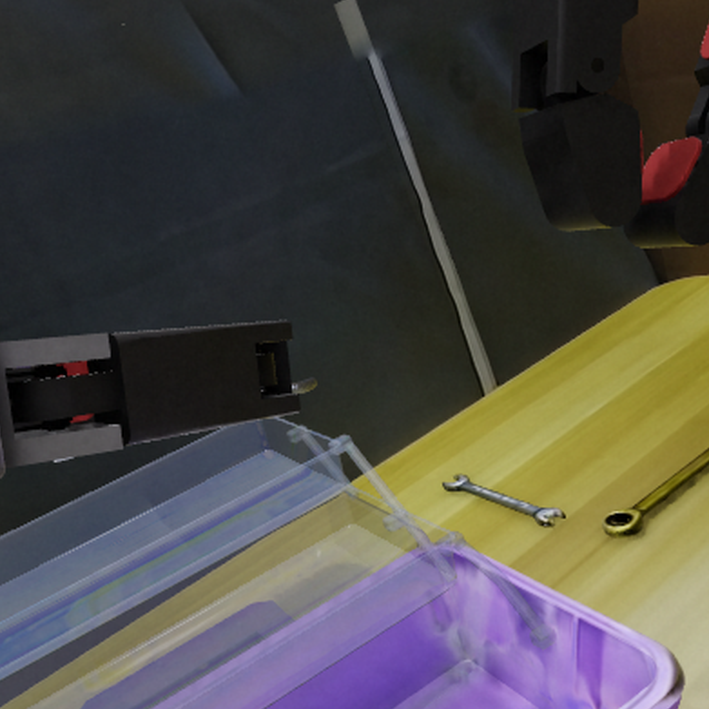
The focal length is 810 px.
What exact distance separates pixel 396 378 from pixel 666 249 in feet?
1.39

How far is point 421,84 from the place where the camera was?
74.2 centimetres

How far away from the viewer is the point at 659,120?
2.990 ft

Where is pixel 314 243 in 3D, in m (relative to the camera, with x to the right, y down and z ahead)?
(-0.033, -0.090, 0.673)

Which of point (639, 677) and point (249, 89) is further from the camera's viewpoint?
point (249, 89)

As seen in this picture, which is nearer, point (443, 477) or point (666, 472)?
point (666, 472)

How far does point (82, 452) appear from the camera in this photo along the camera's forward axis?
0.890ft

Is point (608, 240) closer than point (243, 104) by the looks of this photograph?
No

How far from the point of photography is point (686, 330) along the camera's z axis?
30.66 inches

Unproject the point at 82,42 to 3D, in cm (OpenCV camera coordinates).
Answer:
(-18.4, -20.9, 55.8)

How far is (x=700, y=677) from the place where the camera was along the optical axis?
355 millimetres

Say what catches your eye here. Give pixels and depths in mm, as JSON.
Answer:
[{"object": "gold ratcheting wrench", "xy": [631, 524], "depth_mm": 475}, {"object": "small silver open-end wrench", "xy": [546, 514], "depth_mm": 524}]

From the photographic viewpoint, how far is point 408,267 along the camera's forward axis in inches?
28.92

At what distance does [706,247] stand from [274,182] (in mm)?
529

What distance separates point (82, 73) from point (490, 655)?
17.84 inches

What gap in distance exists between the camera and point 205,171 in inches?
24.14

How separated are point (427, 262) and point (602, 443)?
237 millimetres

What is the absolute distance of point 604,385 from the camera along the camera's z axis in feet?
2.35
